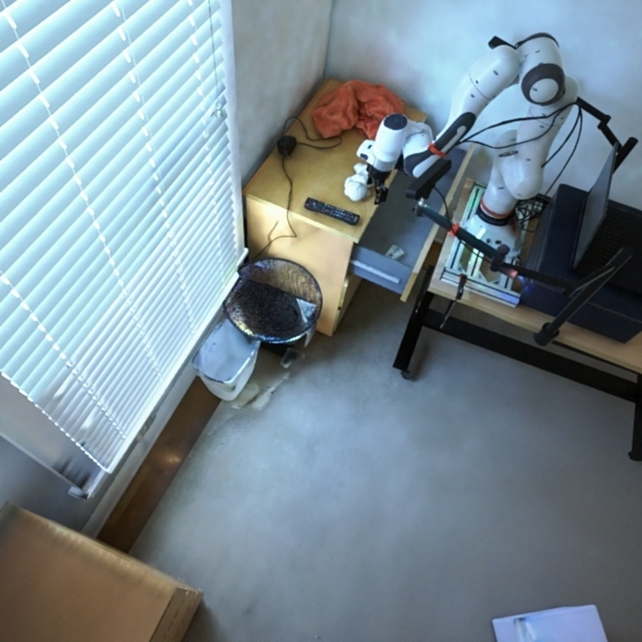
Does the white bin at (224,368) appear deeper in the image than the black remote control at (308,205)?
Yes.
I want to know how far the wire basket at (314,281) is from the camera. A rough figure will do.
2.1 metres.
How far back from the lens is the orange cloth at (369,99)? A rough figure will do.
2.1 metres.
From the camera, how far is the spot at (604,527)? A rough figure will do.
2.2 metres.
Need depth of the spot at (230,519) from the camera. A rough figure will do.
2.1 metres.
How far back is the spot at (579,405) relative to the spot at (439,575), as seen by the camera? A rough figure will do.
0.4 metres.
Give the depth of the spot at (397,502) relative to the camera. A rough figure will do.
2.2 metres.
